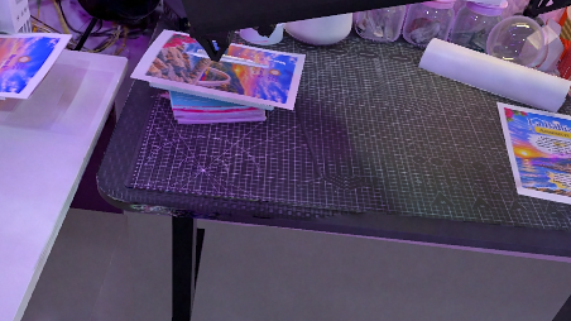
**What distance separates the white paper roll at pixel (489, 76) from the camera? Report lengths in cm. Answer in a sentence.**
The white paper roll at pixel (489, 76) is at a depth of 125.0 cm.

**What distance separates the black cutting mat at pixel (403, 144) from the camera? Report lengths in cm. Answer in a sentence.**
The black cutting mat at pixel (403, 144) is at a depth of 106.9 cm.

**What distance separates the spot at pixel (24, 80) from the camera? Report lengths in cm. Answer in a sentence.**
The spot at pixel (24, 80) is at a depth of 98.9 cm.

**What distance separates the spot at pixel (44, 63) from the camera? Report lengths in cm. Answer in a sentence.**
The spot at pixel (44, 63) is at a depth of 103.1 cm.

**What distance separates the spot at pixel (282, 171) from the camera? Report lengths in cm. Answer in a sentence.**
The spot at pixel (282, 171) is at a depth of 96.2 cm.

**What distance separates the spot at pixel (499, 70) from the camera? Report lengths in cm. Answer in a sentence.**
The spot at pixel (499, 70) is at a depth of 124.6 cm.

